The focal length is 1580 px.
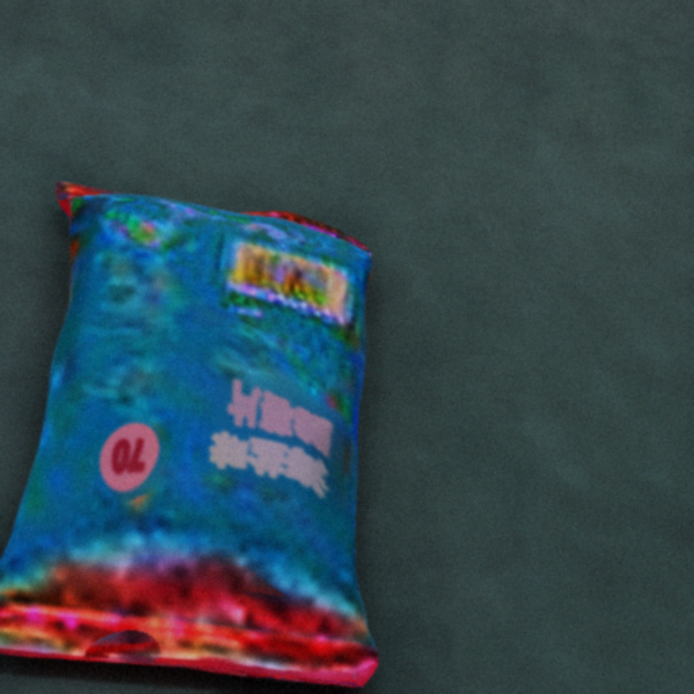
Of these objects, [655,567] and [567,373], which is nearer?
[655,567]

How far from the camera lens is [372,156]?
64.9 cm

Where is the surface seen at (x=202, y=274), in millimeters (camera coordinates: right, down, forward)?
(-50, -25, 544)

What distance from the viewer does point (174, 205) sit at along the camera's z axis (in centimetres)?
56.4

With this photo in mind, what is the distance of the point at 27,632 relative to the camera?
0.483 metres

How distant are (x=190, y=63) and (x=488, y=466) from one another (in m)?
0.217

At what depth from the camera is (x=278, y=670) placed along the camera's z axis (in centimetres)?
49.3

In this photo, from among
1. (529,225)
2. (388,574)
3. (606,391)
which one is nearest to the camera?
(388,574)

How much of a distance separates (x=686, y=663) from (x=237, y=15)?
33.0 cm

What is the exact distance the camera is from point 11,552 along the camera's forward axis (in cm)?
48.9

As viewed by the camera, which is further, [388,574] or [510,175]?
[510,175]

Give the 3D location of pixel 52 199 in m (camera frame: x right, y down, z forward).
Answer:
(-0.112, -0.056, 0.599)

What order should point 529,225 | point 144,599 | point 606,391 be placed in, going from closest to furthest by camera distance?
point 144,599
point 606,391
point 529,225

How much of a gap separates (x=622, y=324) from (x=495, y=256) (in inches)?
2.25

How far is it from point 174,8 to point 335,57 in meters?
0.072

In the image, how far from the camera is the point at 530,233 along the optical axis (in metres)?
0.643

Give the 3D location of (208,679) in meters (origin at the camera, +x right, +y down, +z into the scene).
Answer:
(-0.044, 0.105, 0.500)

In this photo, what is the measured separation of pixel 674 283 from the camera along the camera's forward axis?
25.38 inches

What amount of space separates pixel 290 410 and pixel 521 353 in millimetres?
121

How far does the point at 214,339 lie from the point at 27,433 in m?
0.074

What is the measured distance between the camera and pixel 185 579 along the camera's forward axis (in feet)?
1.619

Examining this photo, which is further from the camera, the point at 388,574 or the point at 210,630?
the point at 388,574

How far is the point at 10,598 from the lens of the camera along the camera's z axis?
48.7 cm
